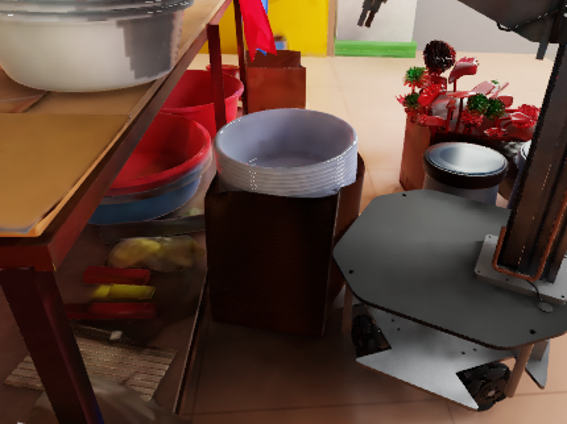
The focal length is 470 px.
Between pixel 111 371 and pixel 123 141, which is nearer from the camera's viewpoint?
pixel 123 141

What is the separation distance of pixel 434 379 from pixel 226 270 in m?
0.571

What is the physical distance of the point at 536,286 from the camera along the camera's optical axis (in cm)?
92.9

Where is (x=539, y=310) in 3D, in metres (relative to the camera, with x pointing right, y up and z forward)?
(0.522, -0.200, 0.911)

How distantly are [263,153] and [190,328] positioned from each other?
51.9 centimetres

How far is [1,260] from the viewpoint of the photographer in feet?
1.569

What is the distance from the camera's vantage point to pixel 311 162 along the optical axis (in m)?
1.342

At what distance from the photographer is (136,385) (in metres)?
1.027

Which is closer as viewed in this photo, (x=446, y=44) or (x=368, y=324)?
(x=368, y=324)

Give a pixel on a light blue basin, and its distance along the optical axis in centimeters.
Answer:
[280,150], 138.0 centimeters

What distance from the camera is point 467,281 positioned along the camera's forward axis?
0.991 meters

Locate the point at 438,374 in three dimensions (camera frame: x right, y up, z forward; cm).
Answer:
(34.3, -36.0, 101.3)

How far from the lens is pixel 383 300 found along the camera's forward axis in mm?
947

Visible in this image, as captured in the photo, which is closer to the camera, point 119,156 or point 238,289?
point 119,156

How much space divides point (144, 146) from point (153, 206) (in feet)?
1.501

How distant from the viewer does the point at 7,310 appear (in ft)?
4.057

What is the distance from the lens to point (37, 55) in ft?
2.397

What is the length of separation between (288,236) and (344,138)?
12.52 inches
